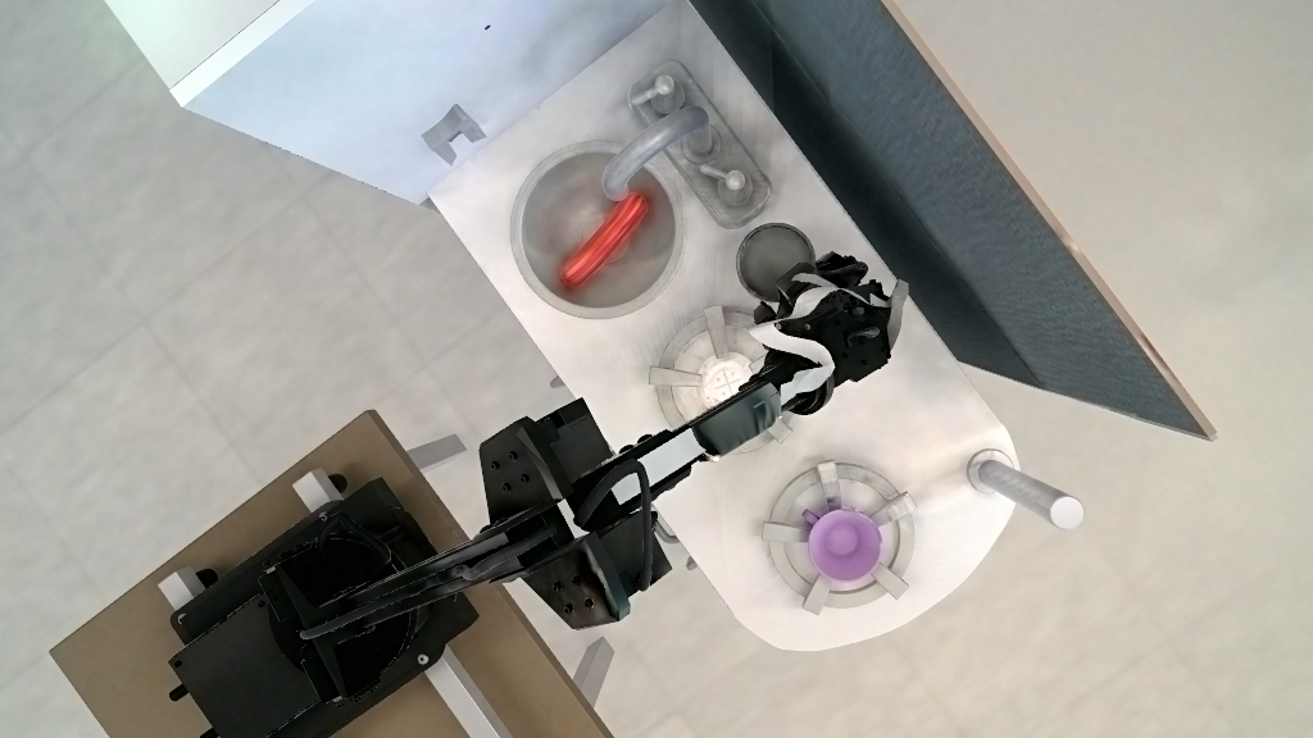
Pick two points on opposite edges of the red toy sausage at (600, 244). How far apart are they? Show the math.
Actual size ≈ 10.7 cm
Opposite edges: (566, 283), (643, 197)
Size in the image = √((643 − 566)² + (283 − 197)²) = 115 px
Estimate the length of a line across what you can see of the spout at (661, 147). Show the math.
Actual size ≈ 9.5 cm
Opposite edges: (601, 181), (709, 121)
Size in the image = √((709 − 601)² + (181 − 121)²) = 124 px
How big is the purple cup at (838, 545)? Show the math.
Actual size ≈ 6.4 cm
Opposite edges: (807, 545), (883, 545)
Size in the image = 883 − 807 = 76 px
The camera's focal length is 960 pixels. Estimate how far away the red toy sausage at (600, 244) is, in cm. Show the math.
Distance = focal length × actual size ÷ size in the image = 960 × 10.7 ÷ 115 = 89.3 cm
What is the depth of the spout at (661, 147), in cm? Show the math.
Distance = focal length × actual size ÷ size in the image = 960 × 9.5 ÷ 124 = 73.5 cm
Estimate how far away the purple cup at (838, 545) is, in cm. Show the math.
Distance = focal length × actual size ÷ size in the image = 960 × 6.4 ÷ 76 = 80.8 cm
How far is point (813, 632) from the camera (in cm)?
87.1
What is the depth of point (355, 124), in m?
0.67
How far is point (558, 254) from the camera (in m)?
0.92
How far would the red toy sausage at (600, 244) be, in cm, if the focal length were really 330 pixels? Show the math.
Distance = focal length × actual size ÷ size in the image = 330 × 10.7 ÷ 115 = 30.7 cm
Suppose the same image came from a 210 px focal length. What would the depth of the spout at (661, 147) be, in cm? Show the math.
Distance = focal length × actual size ÷ size in the image = 210 × 9.5 ÷ 124 = 16.1 cm
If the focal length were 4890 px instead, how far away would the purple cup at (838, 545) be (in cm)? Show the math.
Distance = focal length × actual size ÷ size in the image = 4890 × 6.4 ÷ 76 = 411.8 cm
